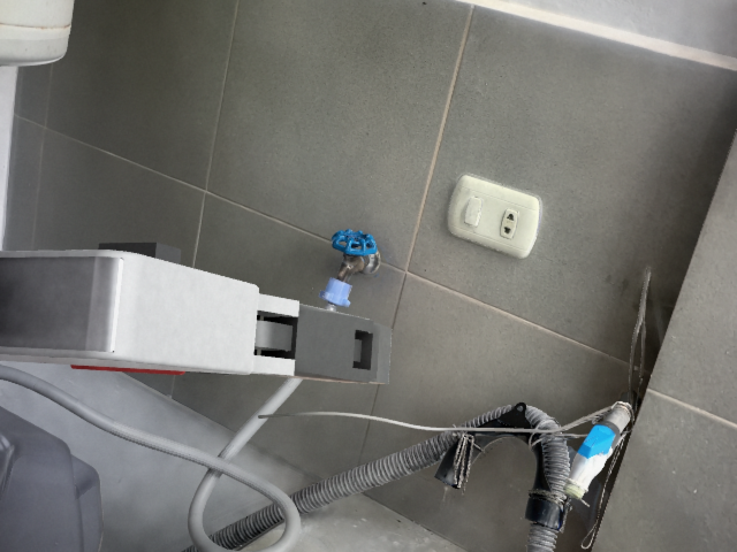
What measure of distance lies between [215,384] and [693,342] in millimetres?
736

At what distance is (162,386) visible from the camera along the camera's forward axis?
1.497m

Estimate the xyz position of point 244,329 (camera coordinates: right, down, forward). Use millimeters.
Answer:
(-61, 26, 458)

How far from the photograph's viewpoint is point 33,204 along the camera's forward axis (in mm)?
1584

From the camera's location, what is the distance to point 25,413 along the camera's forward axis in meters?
1.712

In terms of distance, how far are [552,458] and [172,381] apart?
670 millimetres

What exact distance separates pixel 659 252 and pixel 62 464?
0.672m

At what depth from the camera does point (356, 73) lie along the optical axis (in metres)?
1.217

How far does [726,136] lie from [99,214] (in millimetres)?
960

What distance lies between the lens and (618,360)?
1099 millimetres

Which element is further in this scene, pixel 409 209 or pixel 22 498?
pixel 409 209

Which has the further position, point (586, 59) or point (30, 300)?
point (586, 59)

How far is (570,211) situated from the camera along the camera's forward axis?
3.602 feet

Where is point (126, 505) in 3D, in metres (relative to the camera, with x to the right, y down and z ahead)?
(-0.417, 0.396, 1.613)

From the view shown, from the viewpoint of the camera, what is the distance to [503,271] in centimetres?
115.5

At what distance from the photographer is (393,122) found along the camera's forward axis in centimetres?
120.1

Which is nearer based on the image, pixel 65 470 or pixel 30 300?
pixel 30 300
